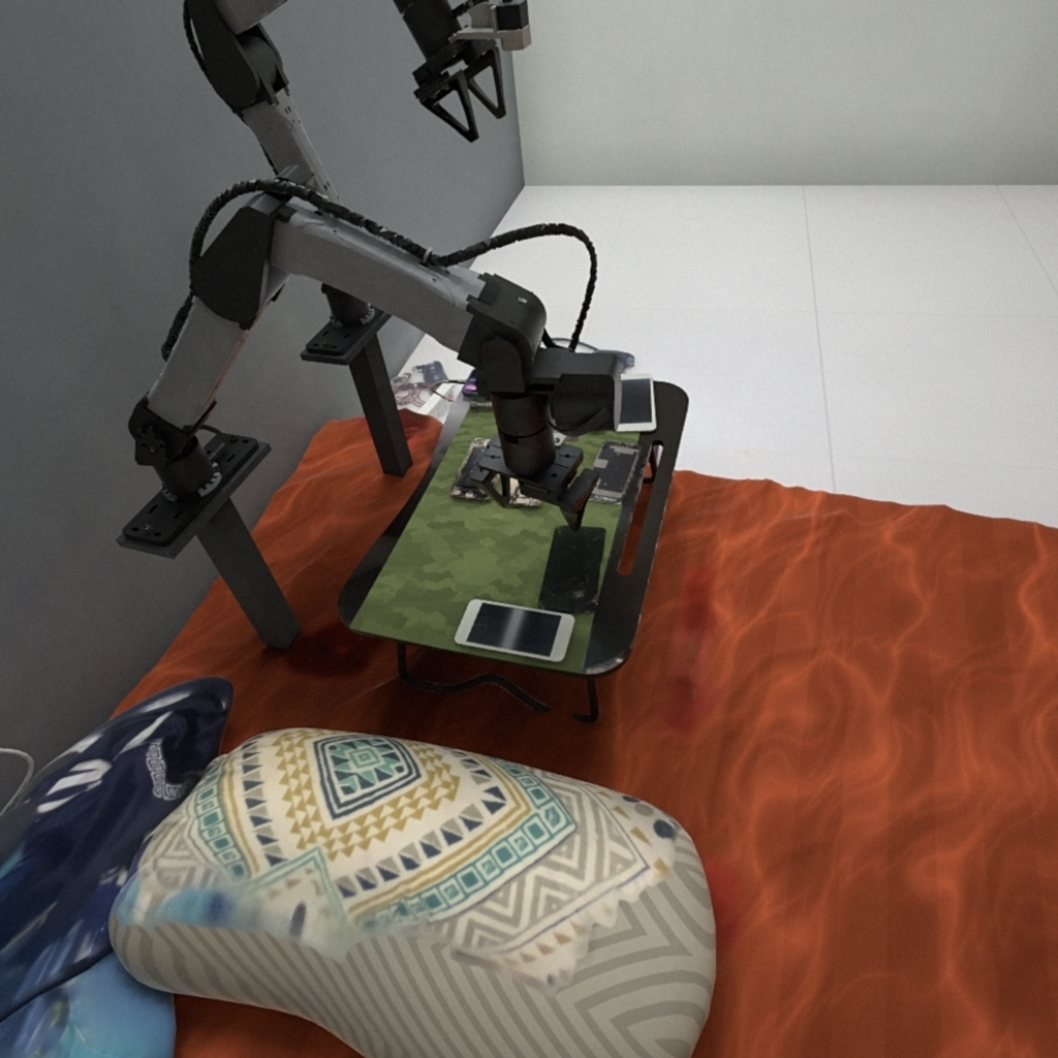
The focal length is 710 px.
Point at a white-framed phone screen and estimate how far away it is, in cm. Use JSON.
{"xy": [477, 621], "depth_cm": 89.0}
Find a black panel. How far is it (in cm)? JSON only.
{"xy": [579, 554], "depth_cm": 95.3}
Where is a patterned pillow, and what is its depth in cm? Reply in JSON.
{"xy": [373, 834], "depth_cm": 76.7}
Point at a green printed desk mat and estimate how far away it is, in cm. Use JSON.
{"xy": [437, 542], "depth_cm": 100.0}
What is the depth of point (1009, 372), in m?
1.644
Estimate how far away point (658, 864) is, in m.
0.752
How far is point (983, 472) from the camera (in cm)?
142.8
